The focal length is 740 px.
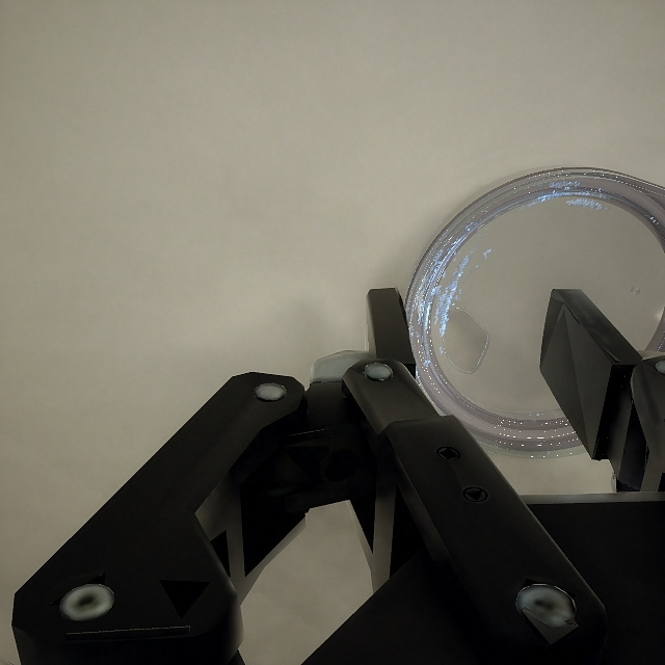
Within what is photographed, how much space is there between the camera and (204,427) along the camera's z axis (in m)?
0.110

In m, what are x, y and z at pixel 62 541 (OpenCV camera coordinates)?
(-0.082, 0.064, 0.226)

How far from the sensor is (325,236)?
18.9 cm

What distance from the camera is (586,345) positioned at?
0.480 ft

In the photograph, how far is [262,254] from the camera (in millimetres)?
190

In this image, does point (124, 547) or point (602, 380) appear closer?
point (124, 547)

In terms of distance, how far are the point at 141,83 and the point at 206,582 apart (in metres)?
0.127

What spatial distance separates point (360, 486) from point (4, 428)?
12.7 centimetres

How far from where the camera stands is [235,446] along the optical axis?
0.346 ft

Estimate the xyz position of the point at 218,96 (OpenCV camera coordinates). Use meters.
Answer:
(-0.027, -0.055, 0.173)

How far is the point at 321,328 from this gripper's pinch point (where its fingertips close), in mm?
44

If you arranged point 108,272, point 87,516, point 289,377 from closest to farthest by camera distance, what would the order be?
point 289,377, point 108,272, point 87,516

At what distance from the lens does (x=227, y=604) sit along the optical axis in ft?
0.259

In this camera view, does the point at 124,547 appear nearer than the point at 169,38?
Yes

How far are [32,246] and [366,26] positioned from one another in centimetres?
9.8

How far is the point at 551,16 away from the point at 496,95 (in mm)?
20

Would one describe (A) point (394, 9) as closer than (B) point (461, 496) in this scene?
No

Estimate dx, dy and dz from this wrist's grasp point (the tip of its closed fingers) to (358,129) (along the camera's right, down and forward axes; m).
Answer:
(-0.026, -0.049, 0.005)

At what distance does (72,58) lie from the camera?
0.553ft

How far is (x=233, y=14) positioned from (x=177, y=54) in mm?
16

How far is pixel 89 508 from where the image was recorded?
0.727 feet

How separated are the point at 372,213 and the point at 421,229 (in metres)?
0.013

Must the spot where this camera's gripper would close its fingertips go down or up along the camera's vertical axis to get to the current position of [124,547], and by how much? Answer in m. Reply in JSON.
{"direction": "down", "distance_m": 0.025}

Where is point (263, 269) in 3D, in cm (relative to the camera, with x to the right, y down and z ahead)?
(-1.8, -1.6, 19.2)

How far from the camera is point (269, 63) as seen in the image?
171 mm

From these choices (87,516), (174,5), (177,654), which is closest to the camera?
(177,654)

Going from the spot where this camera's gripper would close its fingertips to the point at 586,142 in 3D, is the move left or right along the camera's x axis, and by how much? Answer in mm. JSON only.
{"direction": "right", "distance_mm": 30}
